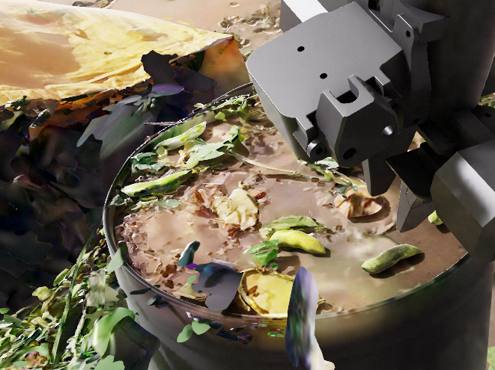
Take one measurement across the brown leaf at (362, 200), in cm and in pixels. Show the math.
Actual span ~ 3.3 cm
Edges: (333, 202), (383, 199)
Span in the image = sqrt((383 - 333)**2 + (202 - 199)**2) = 50 px
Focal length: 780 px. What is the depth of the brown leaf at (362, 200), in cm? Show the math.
Depth = focal length * actual span / span in the image = 780 * 3.3 / 50 = 51.5 cm
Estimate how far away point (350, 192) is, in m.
0.52
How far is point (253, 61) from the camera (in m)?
0.34
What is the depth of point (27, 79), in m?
0.85
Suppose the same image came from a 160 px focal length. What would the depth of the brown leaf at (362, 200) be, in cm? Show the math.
Depth = focal length * actual span / span in the image = 160 * 3.3 / 50 = 10.6 cm
